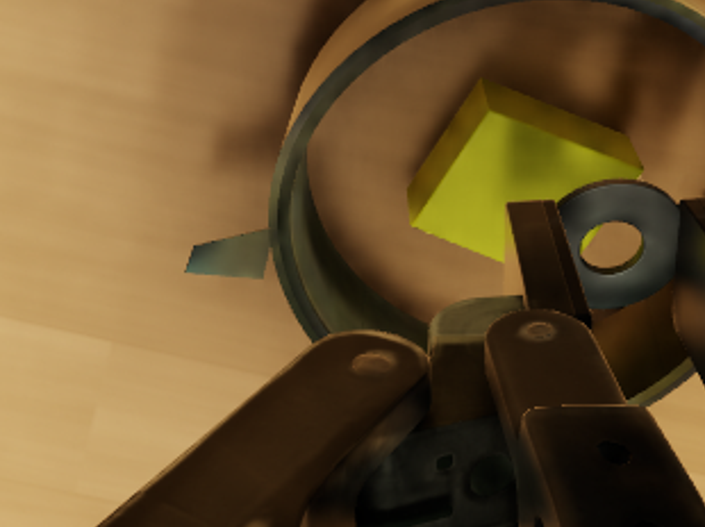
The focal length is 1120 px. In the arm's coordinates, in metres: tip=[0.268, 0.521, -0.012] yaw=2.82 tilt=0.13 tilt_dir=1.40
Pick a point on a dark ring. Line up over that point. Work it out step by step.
Dark ring: pixel (312, 282)
Going straight down, the gripper lands at: (582, 184)
Gap right in the picture ~ -0.047 m
Gap up in the picture ~ -0.015 m
Picture right, in the arm's axes = (cos(yaw), sin(yaw)) = (cos(2.82), sin(2.82)) = (-0.949, 0.316)
Picture up, in the arm's axes = (-sin(yaw), cos(yaw)) = (-0.316, -0.949)
Move = gap right * picture right + gap up * picture up = -0.047 * (-0.949, 0.316) + (-0.015) * (-0.316, -0.949) = (0.049, -0.001) m
Goal = tip + move = (0.268, 0.521) + (0.049, -0.001) = (0.317, 0.520) m
Length of the move = sqrt(0.049**2 + (-0.001)**2) = 0.049 m
Lined up before moving (within 0.02 m)? 0.049 >= 0.02, so no
